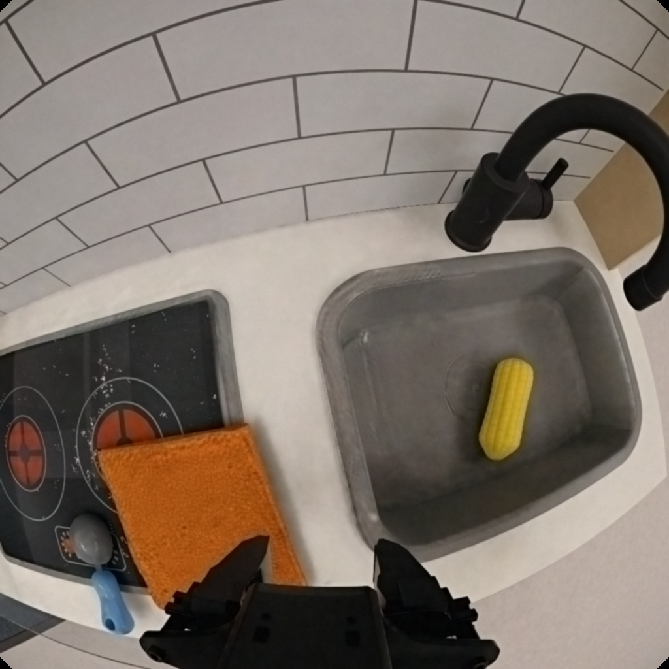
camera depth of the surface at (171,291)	8 inches
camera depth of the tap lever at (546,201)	6 inches
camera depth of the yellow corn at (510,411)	8 inches
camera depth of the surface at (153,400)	7 inches
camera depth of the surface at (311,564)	6 inches
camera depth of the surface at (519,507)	6 inches
